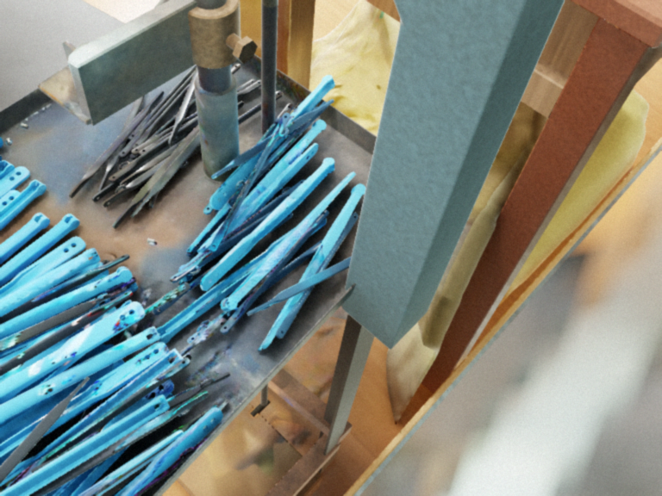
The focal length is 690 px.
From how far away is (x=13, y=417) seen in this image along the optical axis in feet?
1.272

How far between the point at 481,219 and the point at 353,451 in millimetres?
507

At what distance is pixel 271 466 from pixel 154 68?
0.738 metres

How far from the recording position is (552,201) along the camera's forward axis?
2.239ft

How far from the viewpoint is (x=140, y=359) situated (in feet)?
1.335

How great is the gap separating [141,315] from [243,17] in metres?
0.722

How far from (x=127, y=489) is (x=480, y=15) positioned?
298 mm

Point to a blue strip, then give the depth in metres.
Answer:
[318, 217], 0.484 metres

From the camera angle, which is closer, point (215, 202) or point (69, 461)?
point (69, 461)

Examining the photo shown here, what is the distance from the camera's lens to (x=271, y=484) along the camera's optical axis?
98.3 cm

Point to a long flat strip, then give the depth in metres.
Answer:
[32,331], 0.405 metres

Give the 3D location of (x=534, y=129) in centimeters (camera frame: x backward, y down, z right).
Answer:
(-80.4, -13.8, 23.7)

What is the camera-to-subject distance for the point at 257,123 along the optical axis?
539 mm

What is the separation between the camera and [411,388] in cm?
102.6

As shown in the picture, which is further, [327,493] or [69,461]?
[327,493]

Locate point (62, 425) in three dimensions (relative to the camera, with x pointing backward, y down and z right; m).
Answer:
(-0.401, 0.103, -0.156)

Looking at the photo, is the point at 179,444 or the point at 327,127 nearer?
the point at 179,444

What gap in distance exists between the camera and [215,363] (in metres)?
0.429

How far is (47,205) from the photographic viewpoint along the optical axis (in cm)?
48.2
